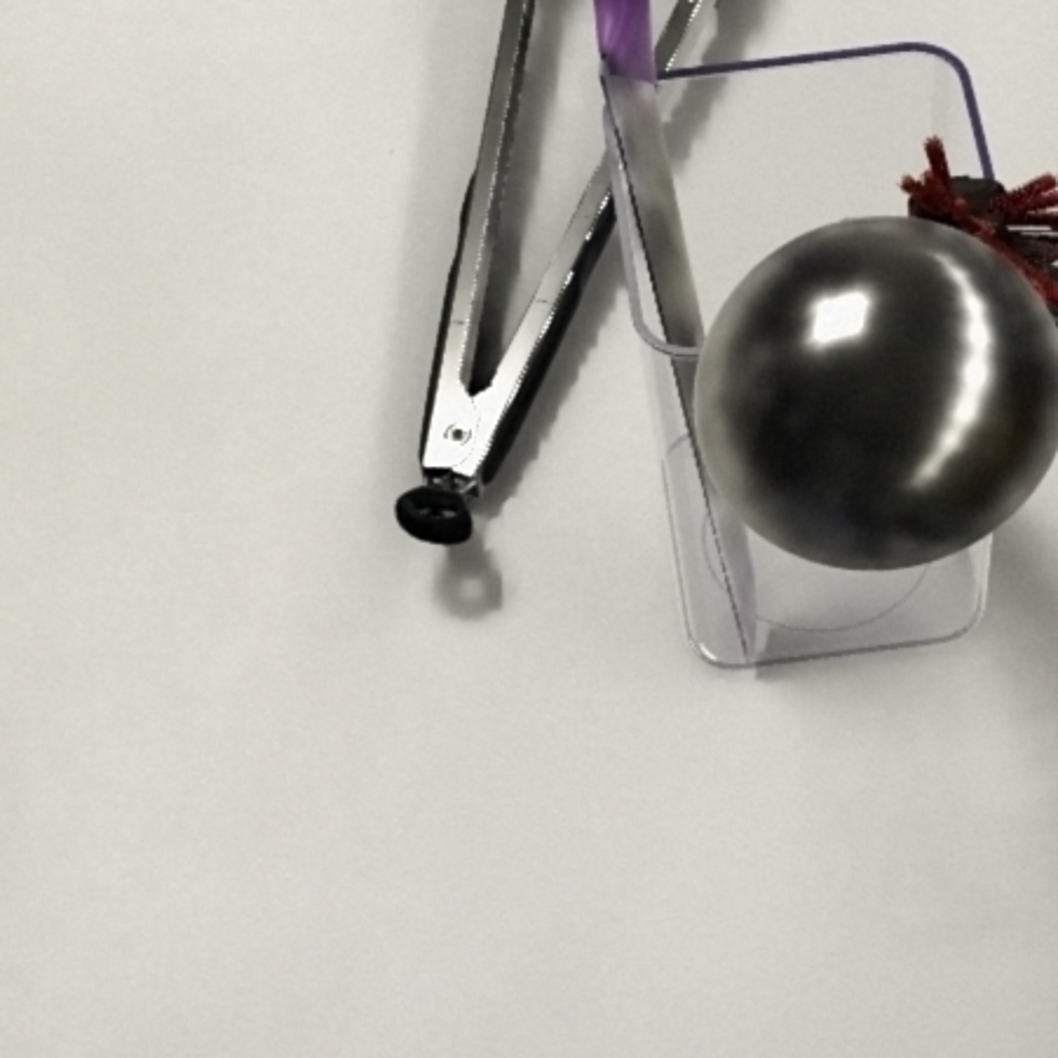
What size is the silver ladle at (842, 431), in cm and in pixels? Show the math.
True size ~ 8.6 cm
Edges: (748, 526), (1011, 263)
Size in the image = sqrt((1011 - 748)**2 + (526 - 263)**2) = 372 px
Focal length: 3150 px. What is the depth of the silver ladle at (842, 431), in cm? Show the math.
Distance = focal length * true size / size in the image = 3150 * 8.6 / 372 = 72.8 cm
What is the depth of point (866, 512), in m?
0.71
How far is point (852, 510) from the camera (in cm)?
71.3
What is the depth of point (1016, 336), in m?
0.72
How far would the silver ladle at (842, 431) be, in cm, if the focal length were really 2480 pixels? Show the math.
Distance = focal length * true size / size in the image = 2480 * 8.6 / 372 = 57.3 cm
